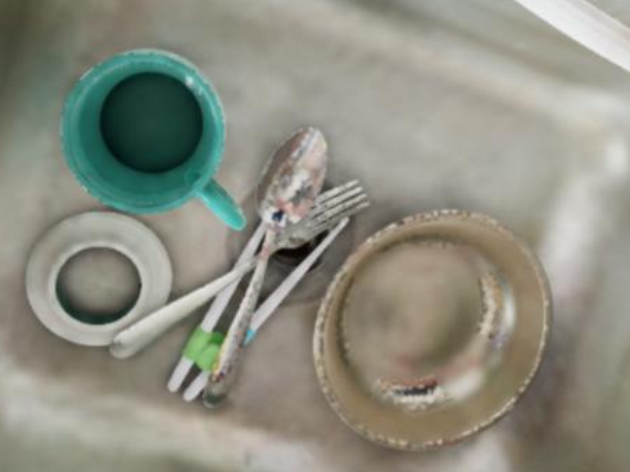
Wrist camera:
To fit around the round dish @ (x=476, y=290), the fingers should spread 162 millimetres.
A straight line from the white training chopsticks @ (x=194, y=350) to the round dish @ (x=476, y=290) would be 201 millimetres long.
